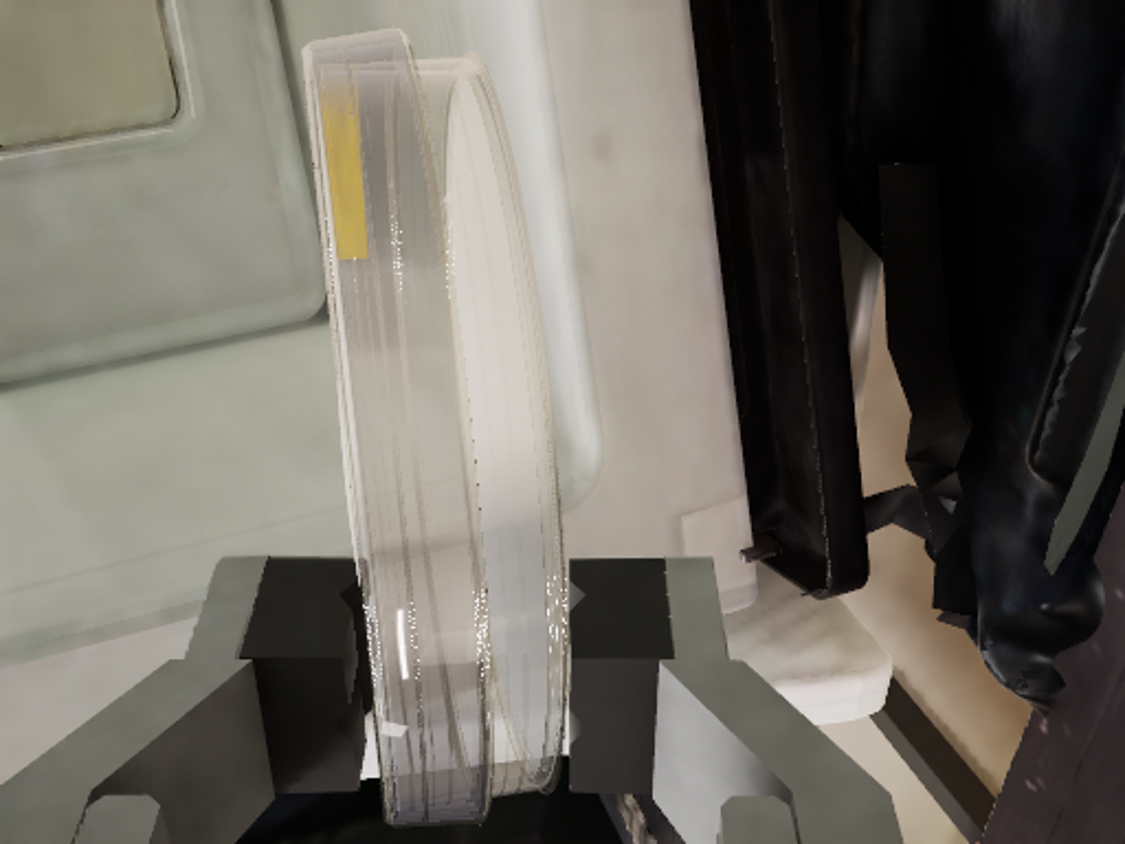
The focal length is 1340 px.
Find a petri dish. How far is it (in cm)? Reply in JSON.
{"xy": [392, 434], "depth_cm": 12.0}
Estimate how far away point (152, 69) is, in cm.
47.3
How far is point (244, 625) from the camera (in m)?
0.125
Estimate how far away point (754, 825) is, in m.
0.103
